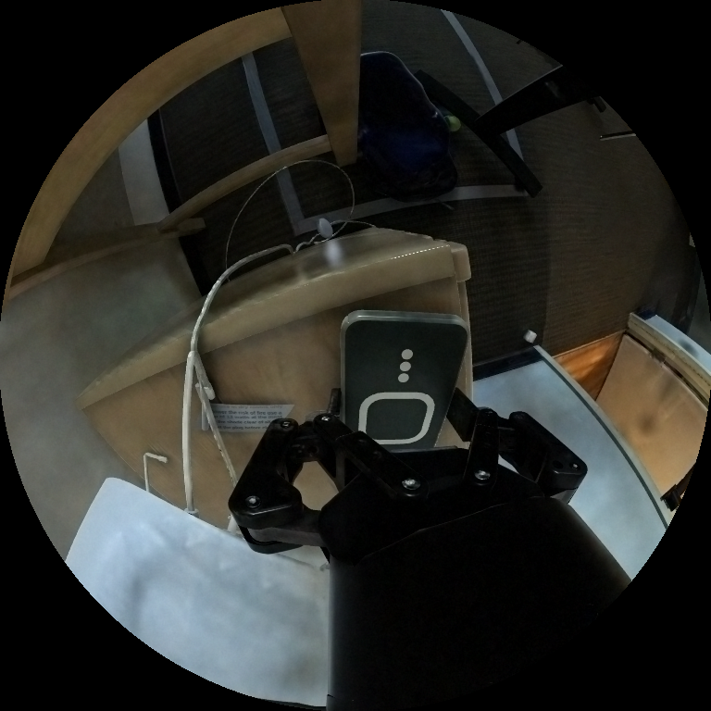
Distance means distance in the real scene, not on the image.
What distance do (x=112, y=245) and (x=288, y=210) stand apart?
565 mm

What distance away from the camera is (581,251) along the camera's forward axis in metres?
0.723

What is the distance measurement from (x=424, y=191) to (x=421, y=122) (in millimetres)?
242

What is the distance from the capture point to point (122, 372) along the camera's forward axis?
0.554ft

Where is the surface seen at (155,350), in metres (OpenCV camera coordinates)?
(-0.168, -0.004, 0.158)

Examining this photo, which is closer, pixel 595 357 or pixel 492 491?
pixel 492 491

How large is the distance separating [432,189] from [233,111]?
2.545ft

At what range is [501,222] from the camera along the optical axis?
0.714 meters

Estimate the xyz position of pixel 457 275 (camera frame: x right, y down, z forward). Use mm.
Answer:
(70, -55, 152)

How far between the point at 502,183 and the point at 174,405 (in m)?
1.082

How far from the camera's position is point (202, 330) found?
14.9 cm

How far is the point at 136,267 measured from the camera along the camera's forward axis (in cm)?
46.9

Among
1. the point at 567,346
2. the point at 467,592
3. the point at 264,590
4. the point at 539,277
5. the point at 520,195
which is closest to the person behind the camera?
the point at 467,592

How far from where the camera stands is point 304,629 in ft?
0.284

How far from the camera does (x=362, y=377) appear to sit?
0.466ft

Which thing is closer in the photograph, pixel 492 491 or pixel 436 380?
pixel 492 491

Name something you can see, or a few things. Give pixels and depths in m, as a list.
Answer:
- rucksack (411, 132): 0.511 m

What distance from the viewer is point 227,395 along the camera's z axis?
183mm
